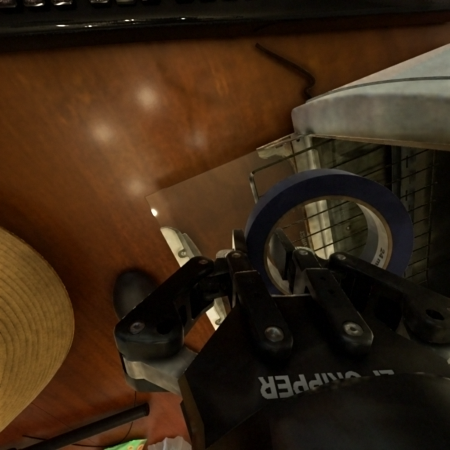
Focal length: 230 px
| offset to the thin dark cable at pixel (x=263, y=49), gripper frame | 20 millimeters right, 150 millimeters up and 116 millimeters forward |
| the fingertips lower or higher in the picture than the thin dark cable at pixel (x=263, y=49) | lower |
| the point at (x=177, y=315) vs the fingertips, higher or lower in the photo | lower |
